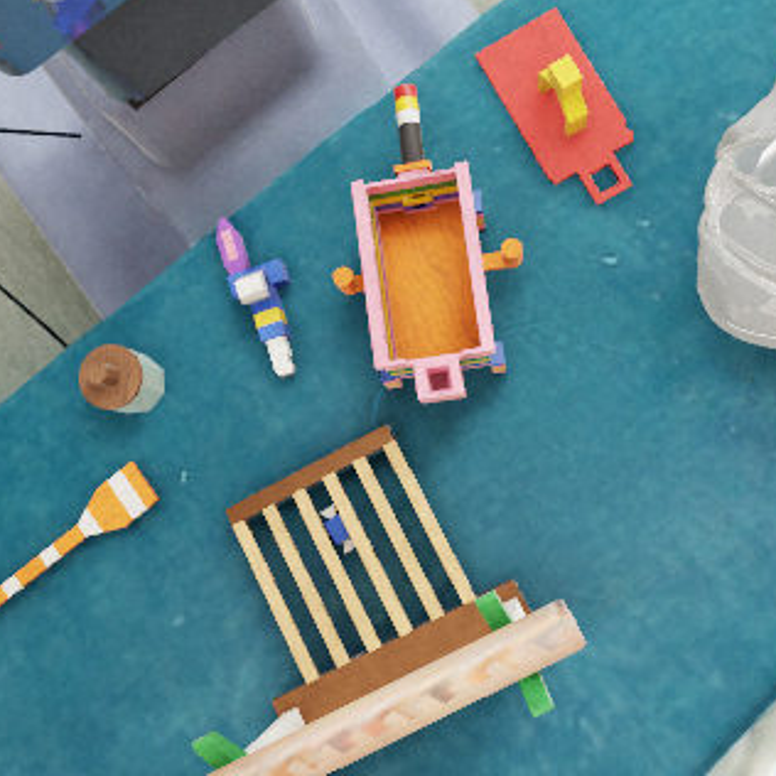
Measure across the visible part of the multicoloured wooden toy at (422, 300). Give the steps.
Actual size ~ 14.4 cm
Opposite edges: (411, 377), (443, 169)
Size in pixels = sqrt((443 - 411)**2 + (377 - 169)**2) = 210 px
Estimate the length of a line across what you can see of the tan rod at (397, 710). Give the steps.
Actual size ~ 2.8 cm
Opposite edges: (385, 686), (409, 733)
Size in pixels = sqrt((409 - 385)**2 + (733 - 686)**2) = 53 px
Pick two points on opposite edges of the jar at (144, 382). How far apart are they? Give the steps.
Actual size ~ 4.3 cm
Opposite edges: (138, 412), (150, 358)
Size in pixels = sqrt((150 - 138)**2 + (412 - 358)**2) = 55 px
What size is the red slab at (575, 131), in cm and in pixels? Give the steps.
Actual size ~ 15.3 cm
Opposite edges: (516, 31), (613, 194)
Size in pixels = sqrt((613 - 516)**2 + (194 - 31)**2) = 190 px
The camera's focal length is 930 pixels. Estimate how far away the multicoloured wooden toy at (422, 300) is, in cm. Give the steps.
Distance from the camera = focal length * actual size / size in pixels = 930 * 14.4 / 210 = 63.8 cm
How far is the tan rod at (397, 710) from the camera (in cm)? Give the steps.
Distance from the camera = focal length * actual size / size in pixels = 930 * 2.8 / 53 = 49.1 cm
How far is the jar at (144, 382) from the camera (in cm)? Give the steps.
Distance from the camera = focal length * actual size / size in pixels = 930 * 4.3 / 55 = 72.7 cm
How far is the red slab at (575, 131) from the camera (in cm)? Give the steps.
Distance from the camera = focal length * actual size / size in pixels = 930 * 15.3 / 190 = 74.9 cm
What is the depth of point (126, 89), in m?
0.75
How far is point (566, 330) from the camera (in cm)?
70.6
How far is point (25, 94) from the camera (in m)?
1.26
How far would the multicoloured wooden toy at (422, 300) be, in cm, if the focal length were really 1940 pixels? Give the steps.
Distance from the camera = focal length * actual size / size in pixels = 1940 * 14.4 / 210 = 133.0 cm
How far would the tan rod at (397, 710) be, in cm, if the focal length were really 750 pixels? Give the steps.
Distance from the camera = focal length * actual size / size in pixels = 750 * 2.8 / 53 = 39.6 cm
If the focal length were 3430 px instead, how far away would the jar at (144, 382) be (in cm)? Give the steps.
Distance from the camera = focal length * actual size / size in pixels = 3430 * 4.3 / 55 = 268.2 cm
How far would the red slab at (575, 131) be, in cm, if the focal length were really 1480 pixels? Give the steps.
Distance from the camera = focal length * actual size / size in pixels = 1480 * 15.3 / 190 = 119.2 cm
